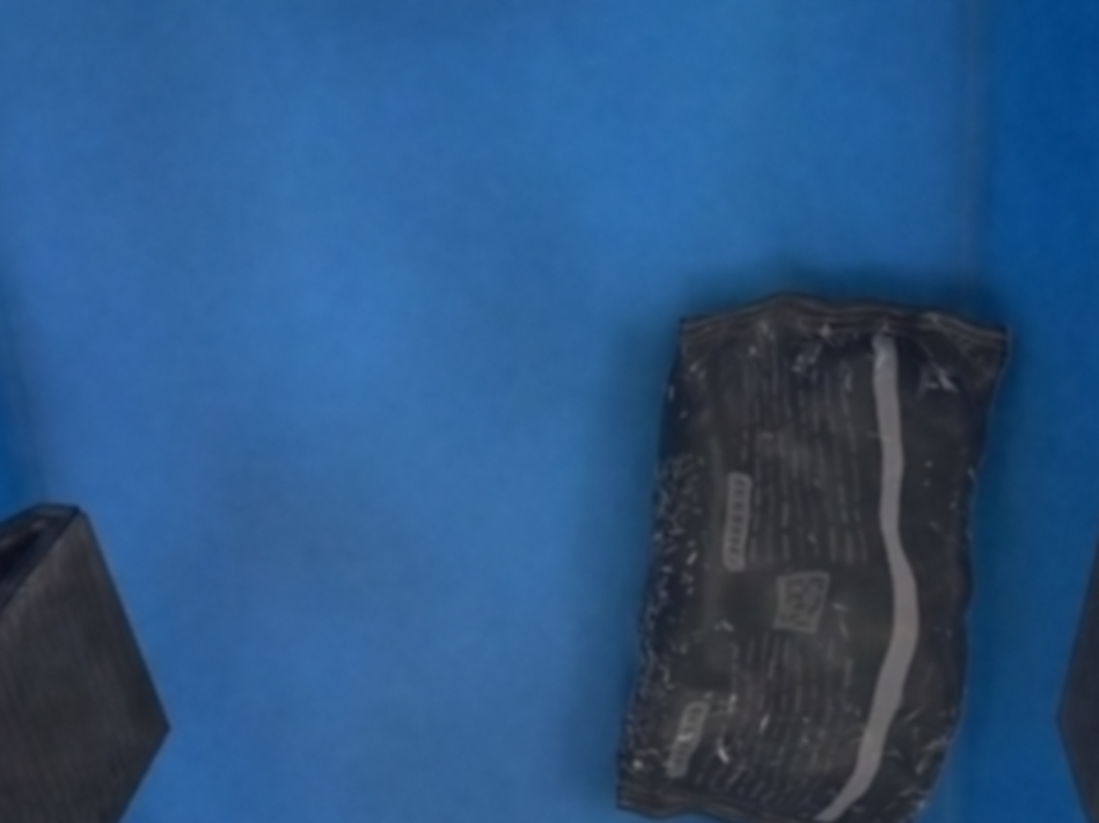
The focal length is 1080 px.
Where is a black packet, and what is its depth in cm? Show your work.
Position in the image: (862, 629)
Edges: (646, 555), (973, 598)
Apparent size = √((973 − 646)² + (598 − 555)²) = 330 px
Physical size ≈ 6.5 cm
Depth = focal length × physical size ÷ apparent size = 1080 × 6.5 ÷ 330 = 21.3 cm
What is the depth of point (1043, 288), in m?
0.203
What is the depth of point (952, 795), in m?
0.255
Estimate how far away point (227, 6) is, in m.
0.187
